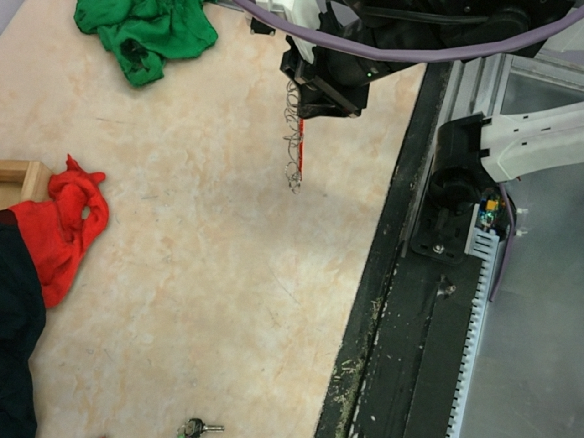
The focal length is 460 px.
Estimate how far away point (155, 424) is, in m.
0.586
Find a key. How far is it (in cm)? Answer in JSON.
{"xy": [203, 428], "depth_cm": 57.9}
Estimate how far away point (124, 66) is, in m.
0.757
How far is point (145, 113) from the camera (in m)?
0.747
